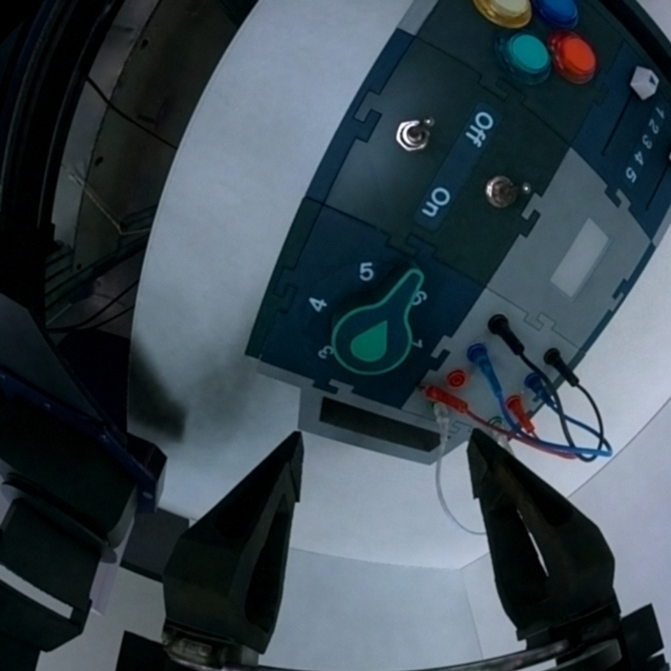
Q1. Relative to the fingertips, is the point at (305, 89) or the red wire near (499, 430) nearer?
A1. The red wire near (499, 430)

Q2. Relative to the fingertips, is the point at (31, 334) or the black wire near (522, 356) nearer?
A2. The black wire near (522, 356)

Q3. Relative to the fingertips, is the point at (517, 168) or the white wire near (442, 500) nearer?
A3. The white wire near (442, 500)

